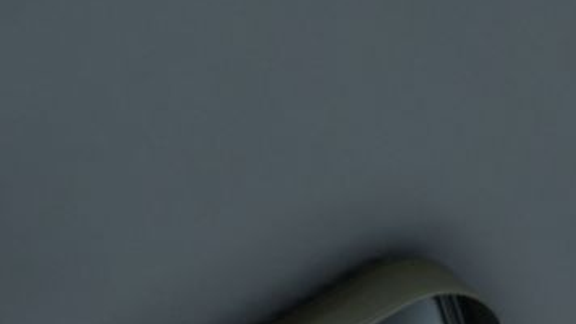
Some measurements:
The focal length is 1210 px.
The z-distance from the camera to the point at 434,302 is 9 inches.
The depth of the point at 366,26 is 8 inches.
The real-world distance between the point at 366,26 and the point at 308,306 is approximately 2 inches.
The point at 531,52 lies at roughly 9 inches from the camera.
